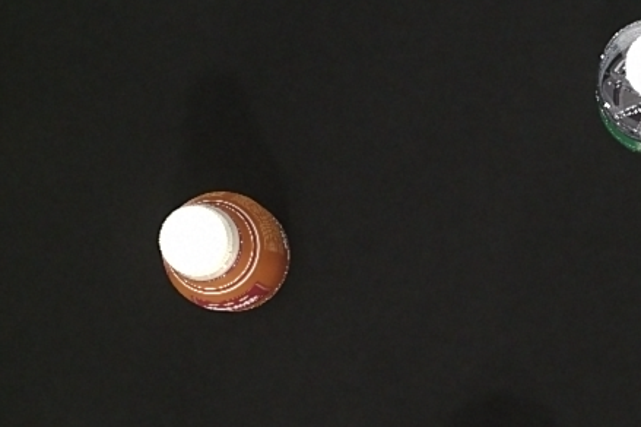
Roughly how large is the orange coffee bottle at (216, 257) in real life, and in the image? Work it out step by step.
Actual size ≈ 6.3 cm
Endpoints: (174, 286), (275, 218)
Apparent size = √((275 - 174)² + (286 - 218)²) = 122 px
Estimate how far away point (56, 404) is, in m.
1.664
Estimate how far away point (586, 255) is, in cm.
165.3
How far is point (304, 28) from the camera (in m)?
1.667
